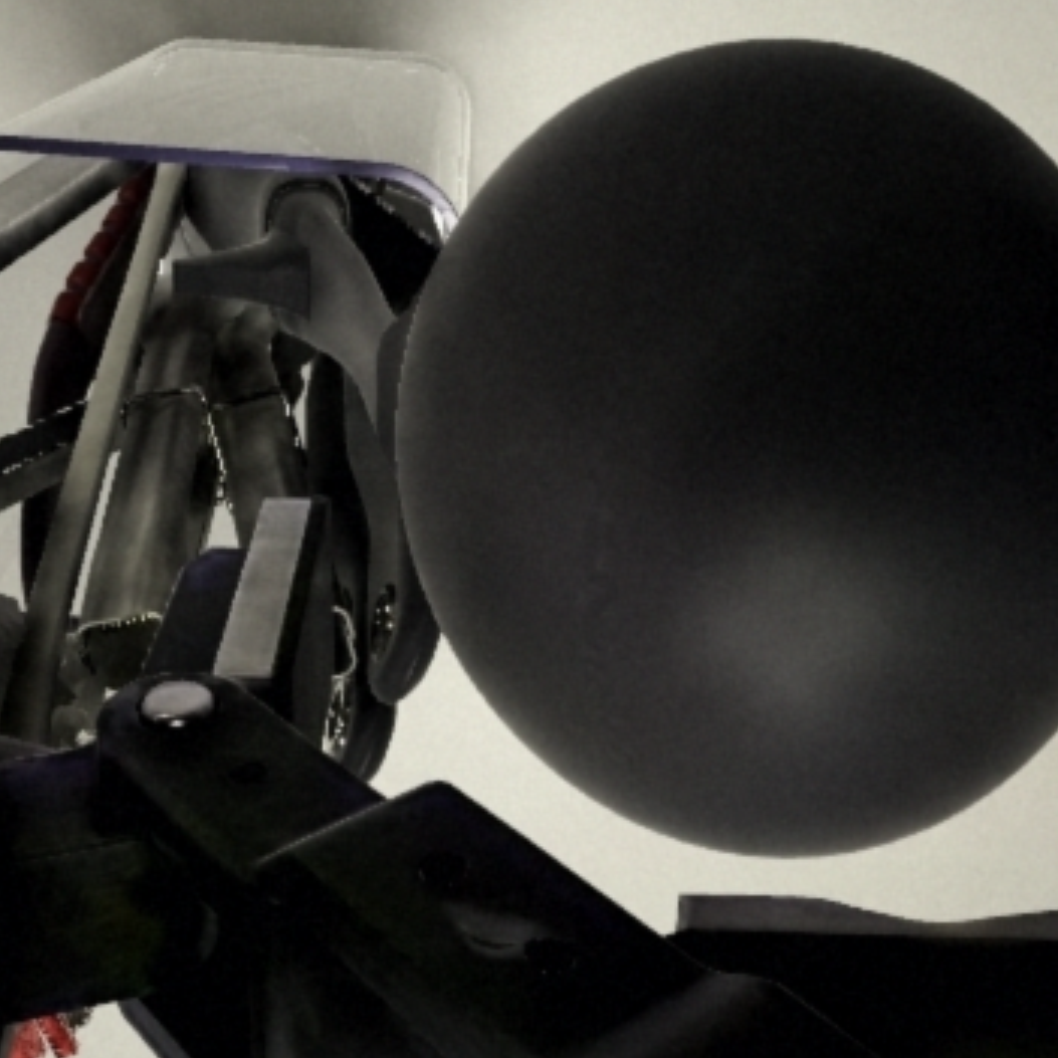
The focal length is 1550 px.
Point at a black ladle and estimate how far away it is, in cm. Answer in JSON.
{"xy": [730, 396], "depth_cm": 14.3}
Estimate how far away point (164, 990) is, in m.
0.112
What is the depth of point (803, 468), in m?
0.141
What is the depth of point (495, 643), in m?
0.167
